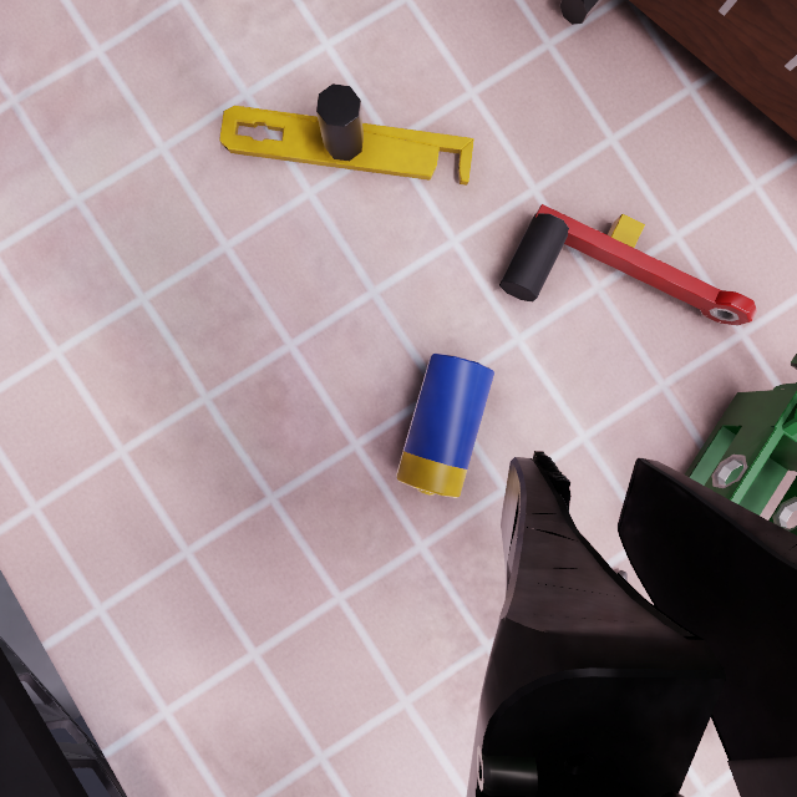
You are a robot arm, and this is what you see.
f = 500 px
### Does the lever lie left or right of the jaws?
Right.

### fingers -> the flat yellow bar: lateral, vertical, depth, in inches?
2.1 inches left, then 3.1 inches up, then 4.8 inches forward.

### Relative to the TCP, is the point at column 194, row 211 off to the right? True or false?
False.

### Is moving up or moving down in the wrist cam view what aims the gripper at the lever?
Up.

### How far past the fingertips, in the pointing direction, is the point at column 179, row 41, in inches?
~5.7 inches.

